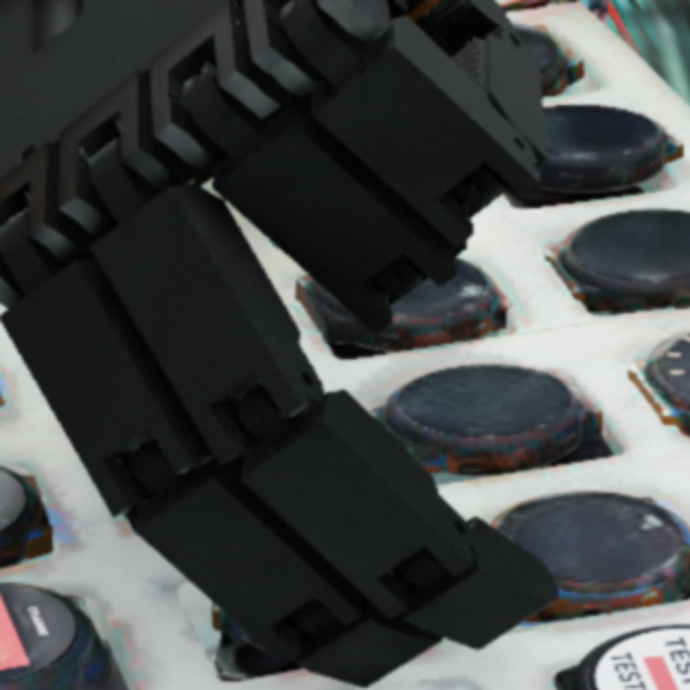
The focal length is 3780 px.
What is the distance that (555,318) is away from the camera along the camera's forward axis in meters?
1.07

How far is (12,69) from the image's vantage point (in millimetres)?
908

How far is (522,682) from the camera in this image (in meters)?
0.91

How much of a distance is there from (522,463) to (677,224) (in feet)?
0.46

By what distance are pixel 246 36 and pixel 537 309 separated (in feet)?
0.84

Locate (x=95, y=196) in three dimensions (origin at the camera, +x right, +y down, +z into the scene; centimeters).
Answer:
(-5.6, -3.4, 85.3)

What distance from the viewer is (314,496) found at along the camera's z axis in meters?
0.84

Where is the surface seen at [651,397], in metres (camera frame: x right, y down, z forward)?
(0.083, 0.014, 1.027)

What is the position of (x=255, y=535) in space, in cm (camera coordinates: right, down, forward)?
(-2.0, 4.3, 85.6)

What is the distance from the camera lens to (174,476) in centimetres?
85.3

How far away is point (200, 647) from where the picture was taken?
3.047 ft

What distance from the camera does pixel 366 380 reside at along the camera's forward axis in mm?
1049

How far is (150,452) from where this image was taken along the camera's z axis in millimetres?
853

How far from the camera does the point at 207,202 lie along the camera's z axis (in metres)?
0.85
